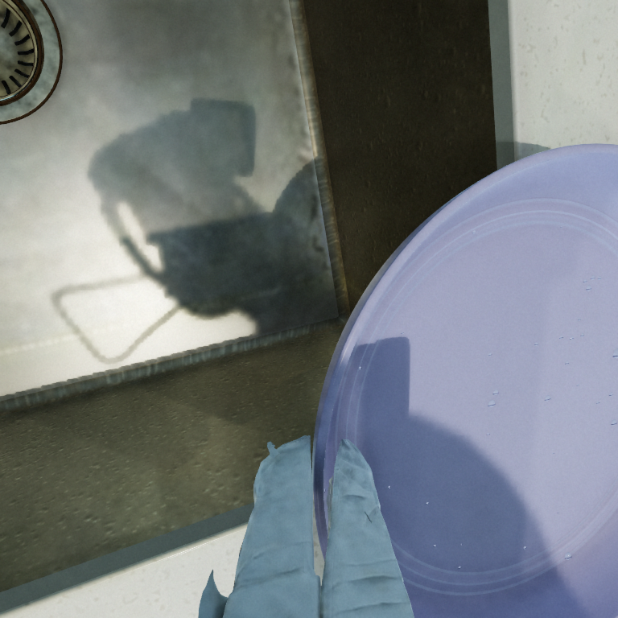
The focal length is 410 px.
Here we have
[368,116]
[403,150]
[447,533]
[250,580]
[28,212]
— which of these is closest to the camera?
[250,580]

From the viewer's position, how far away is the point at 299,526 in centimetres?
9.0

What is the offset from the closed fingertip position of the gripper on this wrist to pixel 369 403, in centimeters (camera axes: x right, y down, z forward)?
(1.9, -1.2, 2.0)

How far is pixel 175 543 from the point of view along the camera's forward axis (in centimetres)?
16.8

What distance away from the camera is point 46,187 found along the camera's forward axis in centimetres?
30.4

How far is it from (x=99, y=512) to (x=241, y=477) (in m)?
0.068

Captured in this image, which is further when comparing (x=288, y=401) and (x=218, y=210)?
(x=218, y=210)

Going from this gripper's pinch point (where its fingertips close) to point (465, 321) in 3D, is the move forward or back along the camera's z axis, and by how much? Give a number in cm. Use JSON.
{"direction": "forward", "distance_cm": 2.7}

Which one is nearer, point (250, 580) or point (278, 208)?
point (250, 580)

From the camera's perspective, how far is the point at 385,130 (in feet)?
0.870

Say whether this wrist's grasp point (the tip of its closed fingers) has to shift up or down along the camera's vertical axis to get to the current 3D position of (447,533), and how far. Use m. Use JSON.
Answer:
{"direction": "down", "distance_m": 0.047}

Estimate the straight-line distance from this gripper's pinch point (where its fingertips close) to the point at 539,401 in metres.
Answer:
0.105

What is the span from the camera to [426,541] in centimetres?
16.6

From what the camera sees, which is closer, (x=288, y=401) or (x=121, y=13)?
(x=288, y=401)

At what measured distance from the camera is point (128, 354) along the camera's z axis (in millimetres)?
343

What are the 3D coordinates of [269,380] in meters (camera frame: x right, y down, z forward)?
(-0.029, 0.053, 0.304)

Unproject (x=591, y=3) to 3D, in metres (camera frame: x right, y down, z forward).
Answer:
(0.121, -0.131, 0.174)

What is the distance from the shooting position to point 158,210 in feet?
1.082

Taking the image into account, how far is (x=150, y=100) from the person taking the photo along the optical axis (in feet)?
1.030

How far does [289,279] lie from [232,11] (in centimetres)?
21.8

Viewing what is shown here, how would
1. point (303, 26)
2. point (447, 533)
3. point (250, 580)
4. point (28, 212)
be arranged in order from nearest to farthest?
point (250, 580) → point (447, 533) → point (28, 212) → point (303, 26)

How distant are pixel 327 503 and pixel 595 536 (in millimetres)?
155

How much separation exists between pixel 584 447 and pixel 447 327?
99 mm

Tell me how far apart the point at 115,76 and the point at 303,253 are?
19.9cm

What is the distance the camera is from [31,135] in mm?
295

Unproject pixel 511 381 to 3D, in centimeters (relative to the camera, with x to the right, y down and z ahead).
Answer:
(8.2, 3.0, 16.5)

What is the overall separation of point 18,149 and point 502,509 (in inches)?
14.84
